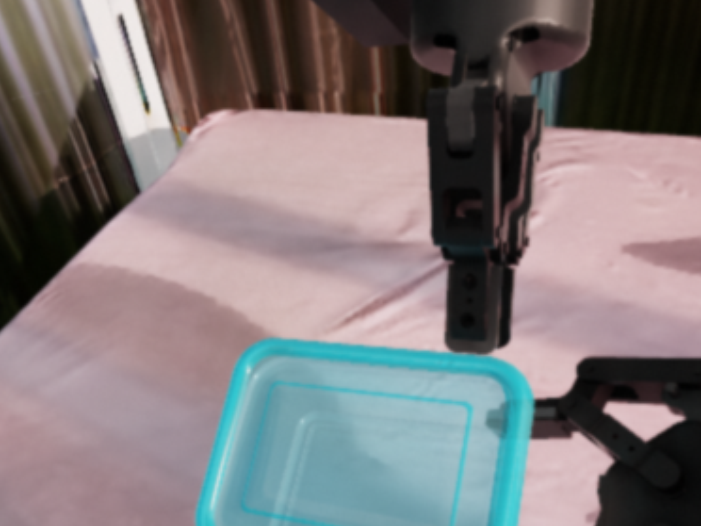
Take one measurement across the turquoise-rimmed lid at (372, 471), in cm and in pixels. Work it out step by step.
Actual size: about 14.2 cm
Edges: (211, 449), (521, 493)
Size in the image = sqrt((521 - 211)^2 + (493 - 449)^2) = 313 px
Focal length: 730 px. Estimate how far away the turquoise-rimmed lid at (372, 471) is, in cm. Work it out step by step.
Depth = focal length * actual size / size in the image = 730 * 14.2 / 313 = 33.1 cm
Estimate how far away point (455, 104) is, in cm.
25.7
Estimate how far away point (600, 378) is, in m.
0.332
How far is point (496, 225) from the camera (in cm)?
27.7
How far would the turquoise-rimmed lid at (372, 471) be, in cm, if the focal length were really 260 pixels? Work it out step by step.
Depth = focal length * actual size / size in the image = 260 * 14.2 / 313 = 11.8 cm
